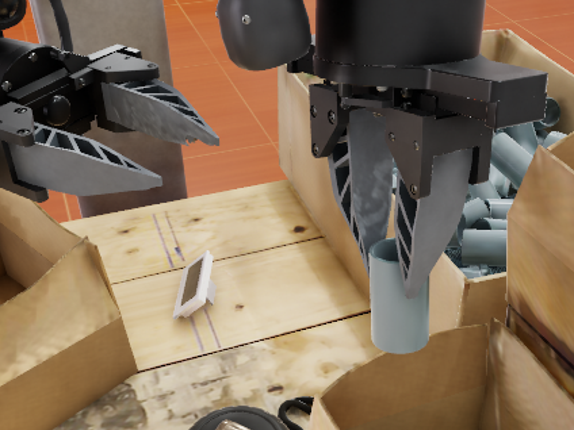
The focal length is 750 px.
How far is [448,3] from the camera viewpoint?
0.908 ft

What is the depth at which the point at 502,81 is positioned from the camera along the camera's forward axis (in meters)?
0.250

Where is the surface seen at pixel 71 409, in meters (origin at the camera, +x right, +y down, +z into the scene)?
(-0.150, 0.136, 0.524)

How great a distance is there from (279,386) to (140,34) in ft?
1.292

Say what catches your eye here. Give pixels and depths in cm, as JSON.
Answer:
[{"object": "grey coupler", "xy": [389, 311], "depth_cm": 34.2}]

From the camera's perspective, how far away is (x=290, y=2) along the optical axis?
0.270 meters

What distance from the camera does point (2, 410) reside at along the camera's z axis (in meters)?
0.475

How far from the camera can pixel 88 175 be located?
14.52 inches

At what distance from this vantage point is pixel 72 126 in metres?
0.431

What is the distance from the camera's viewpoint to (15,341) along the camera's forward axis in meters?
0.469

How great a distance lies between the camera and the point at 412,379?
17.09 inches

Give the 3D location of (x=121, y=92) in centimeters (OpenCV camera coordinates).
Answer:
(-8.8, -6.4, 42.3)
